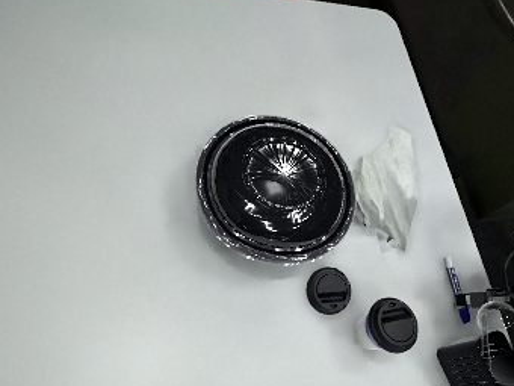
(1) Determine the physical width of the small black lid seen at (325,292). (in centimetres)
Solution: 7.3
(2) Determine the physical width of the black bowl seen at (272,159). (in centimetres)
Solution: 26.6
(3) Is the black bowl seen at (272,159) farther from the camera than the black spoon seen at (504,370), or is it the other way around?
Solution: black bowl
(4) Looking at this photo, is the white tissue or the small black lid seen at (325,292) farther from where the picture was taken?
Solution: white tissue
